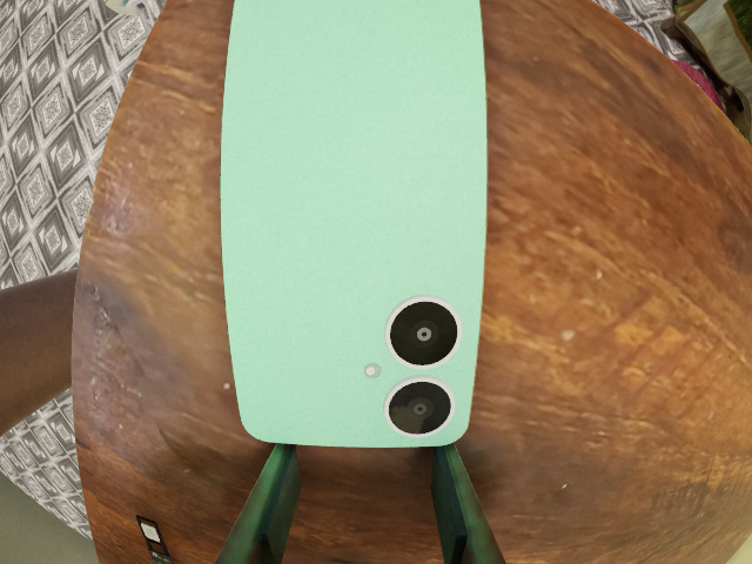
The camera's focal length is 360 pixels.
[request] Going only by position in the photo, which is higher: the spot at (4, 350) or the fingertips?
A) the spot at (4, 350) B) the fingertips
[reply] A
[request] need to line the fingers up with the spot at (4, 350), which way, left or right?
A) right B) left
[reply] B
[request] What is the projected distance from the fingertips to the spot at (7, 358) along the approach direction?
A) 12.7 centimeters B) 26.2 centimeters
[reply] A
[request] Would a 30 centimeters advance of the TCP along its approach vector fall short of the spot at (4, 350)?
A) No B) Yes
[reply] A
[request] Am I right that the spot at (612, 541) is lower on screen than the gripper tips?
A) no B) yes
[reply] B
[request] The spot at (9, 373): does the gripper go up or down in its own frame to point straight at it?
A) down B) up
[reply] A
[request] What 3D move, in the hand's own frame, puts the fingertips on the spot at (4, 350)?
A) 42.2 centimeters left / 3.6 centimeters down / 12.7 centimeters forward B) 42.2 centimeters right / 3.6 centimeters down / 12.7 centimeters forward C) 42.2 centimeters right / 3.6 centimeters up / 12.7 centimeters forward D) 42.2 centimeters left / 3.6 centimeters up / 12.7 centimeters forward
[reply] A
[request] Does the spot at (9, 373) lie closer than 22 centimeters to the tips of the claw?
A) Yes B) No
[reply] B
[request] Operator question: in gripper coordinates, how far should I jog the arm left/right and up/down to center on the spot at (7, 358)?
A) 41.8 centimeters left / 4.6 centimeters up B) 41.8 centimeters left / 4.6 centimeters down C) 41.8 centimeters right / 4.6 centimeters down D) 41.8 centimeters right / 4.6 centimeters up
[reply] B
